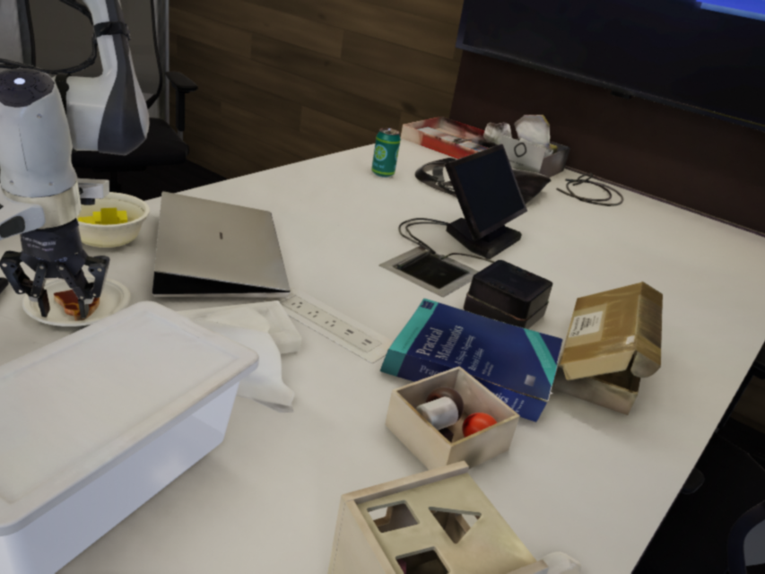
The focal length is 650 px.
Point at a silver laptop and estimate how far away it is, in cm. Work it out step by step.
Pixel: (204, 245)
Opposite edges: (157, 244), (278, 245)
Apparent size = √((278 - 157)² + (245 - 244)²) = 121 px
Actual size ≈ 23.4 cm
Depth = focal length · actual size / apparent size = 650 · 23.4 / 121 = 125.7 cm
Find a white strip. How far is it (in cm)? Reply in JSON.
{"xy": [326, 317], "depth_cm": 111.1}
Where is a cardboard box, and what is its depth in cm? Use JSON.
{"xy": [600, 376], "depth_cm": 108.4}
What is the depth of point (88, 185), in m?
0.916
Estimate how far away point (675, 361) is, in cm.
116.7
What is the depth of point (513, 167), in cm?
196.7
